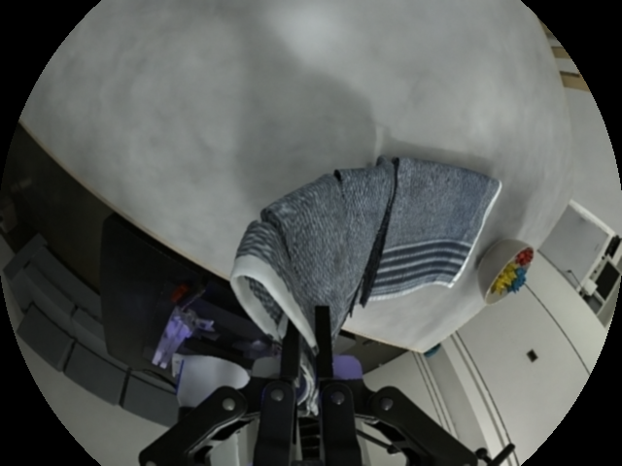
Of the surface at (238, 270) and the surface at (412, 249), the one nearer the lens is the surface at (238, 270).
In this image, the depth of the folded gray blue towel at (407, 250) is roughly 0.291 m.
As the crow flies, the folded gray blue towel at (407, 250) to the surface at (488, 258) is 0.194 m.
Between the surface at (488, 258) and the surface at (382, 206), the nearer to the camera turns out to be the surface at (382, 206).
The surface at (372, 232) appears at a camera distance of 0.188 m.
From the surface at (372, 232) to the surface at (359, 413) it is 0.149 m.
